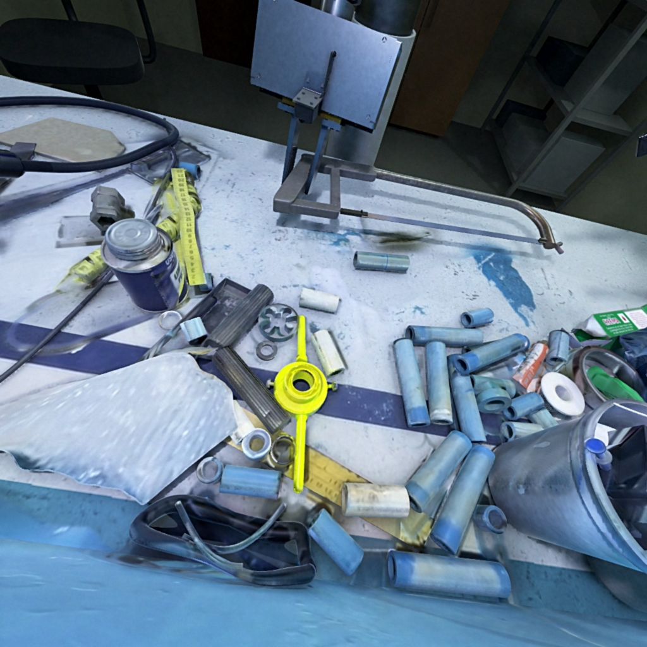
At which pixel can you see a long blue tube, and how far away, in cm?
(430, 483), 27.1 cm

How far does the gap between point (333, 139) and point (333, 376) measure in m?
0.793

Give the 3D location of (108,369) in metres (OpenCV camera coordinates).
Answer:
(-0.223, 0.048, 0.297)

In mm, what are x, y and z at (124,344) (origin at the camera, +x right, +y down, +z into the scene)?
(-218, 23, 313)

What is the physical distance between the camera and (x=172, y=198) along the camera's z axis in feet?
1.443

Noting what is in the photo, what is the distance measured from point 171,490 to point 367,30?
50.3 centimetres

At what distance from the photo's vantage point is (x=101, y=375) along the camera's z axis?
0.840 feet

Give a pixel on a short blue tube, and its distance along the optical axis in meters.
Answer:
(530, 400), 0.340 meters

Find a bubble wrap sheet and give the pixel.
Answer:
(143,435)

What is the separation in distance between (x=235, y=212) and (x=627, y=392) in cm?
57.9

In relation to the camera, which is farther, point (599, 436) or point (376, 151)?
point (376, 151)

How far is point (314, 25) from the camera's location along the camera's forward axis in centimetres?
31.7

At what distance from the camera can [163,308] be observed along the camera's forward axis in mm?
334

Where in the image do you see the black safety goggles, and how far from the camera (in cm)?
(198, 526), 22.7 cm

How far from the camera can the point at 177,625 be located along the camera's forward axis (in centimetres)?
12.6

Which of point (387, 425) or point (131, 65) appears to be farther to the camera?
point (131, 65)

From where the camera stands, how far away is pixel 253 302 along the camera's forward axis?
339 millimetres

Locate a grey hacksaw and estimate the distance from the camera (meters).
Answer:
(293, 194), 0.398 meters

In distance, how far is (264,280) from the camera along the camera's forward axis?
1.281 ft

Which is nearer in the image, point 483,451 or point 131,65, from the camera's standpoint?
point 483,451

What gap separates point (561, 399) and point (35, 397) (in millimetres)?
573

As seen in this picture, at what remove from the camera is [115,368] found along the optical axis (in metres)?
0.299
